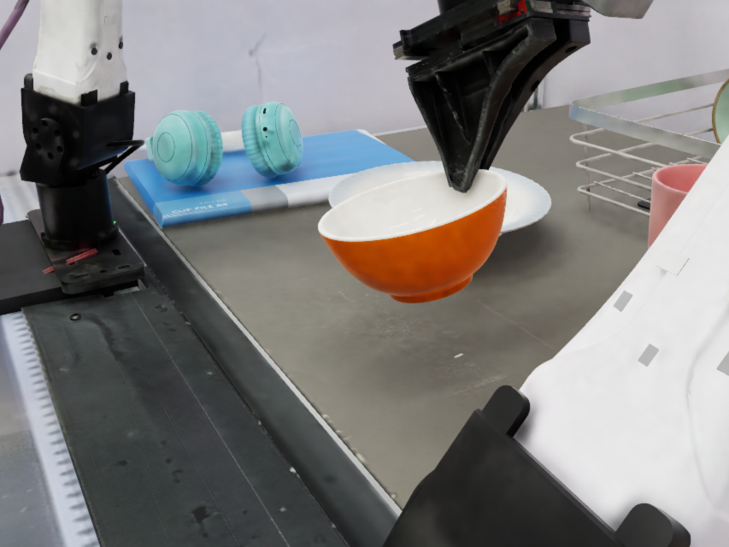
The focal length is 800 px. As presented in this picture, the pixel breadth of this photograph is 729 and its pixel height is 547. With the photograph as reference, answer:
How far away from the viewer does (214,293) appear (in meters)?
0.686

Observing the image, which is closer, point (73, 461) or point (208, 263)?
point (73, 461)

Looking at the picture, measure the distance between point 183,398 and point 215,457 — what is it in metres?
0.070

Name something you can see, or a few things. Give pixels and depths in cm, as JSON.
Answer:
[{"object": "metal wire dish rack", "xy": [627, 127], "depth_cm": 72.9}, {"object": "orange bowl", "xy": [391, 251], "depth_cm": 44.4}, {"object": "turquoise headphones", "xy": [271, 148], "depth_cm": 86.4}]

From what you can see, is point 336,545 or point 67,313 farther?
point 67,313

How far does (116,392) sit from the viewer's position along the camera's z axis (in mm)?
534

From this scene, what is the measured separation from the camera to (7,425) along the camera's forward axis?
1.652 ft

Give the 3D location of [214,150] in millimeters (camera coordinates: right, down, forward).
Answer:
(-161, -132, 855)

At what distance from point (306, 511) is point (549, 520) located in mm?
262

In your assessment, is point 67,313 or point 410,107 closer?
point 67,313

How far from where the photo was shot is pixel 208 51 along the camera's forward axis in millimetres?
1045

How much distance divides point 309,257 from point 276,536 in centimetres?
36.5

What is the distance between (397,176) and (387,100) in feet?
1.311

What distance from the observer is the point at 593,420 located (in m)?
0.197

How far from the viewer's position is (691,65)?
1057 mm

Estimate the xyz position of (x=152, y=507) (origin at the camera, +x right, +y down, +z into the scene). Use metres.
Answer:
(-0.115, 0.127, 0.431)

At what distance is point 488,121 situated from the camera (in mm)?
491

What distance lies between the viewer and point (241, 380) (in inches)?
22.45
